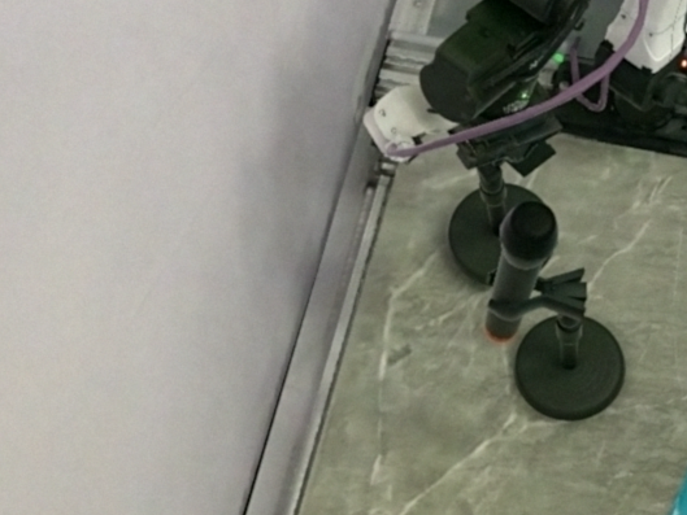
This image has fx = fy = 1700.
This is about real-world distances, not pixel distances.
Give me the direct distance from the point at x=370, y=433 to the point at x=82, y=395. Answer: approx. 0.55 m
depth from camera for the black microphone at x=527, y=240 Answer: approx. 1.39 m
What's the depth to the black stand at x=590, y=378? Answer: approx. 1.70 m
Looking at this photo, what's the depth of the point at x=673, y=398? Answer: approx. 1.70 m
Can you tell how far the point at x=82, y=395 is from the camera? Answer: approx. 1.23 m
